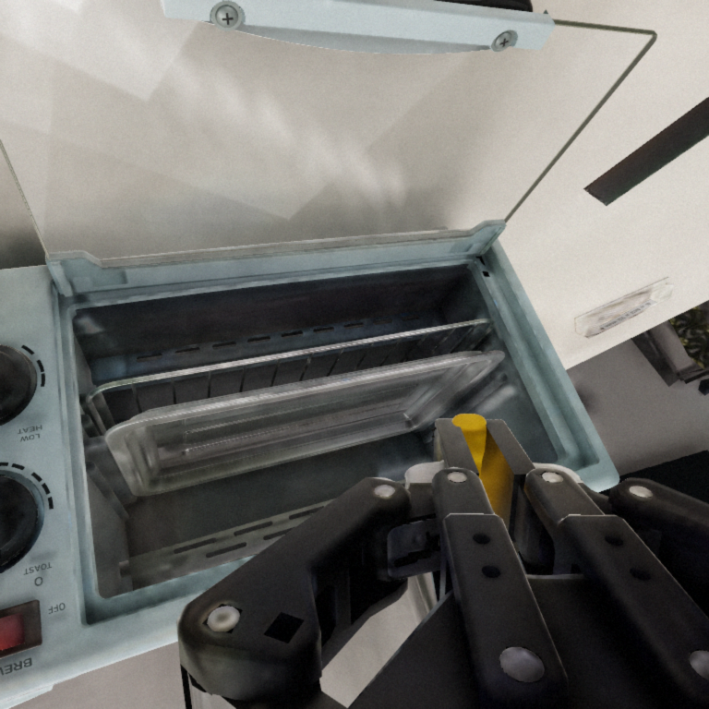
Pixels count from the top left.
I want to know how far the surface at x=75, y=390 is from the camera. Answer: Roughly 0.227 m.
In this photo, does the surface at x=33, y=328 lie less than 0.42 m from the point the shot was taken from? Answer: Yes.
distance camera the surface at x=355, y=510 Answer: Roughly 0.110 m from the viewpoint.
From where the camera is, is the surface at x=639, y=83 the more distant one compared to the surface at x=483, y=695? Answer: Yes.
How far back from the lens is the surface at x=207, y=282? Answer: The camera is 0.270 m from the surface at x=207, y=282.
So how far away from us is the surface at x=353, y=550 in this picture? Answer: That's 0.104 m.
